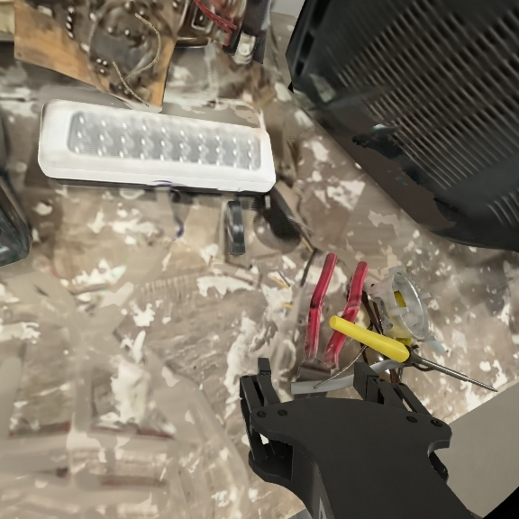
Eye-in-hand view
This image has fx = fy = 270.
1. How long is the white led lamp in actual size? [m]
0.245 meters.
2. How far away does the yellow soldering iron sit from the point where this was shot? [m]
0.295 meters.
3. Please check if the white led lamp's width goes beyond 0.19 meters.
No.
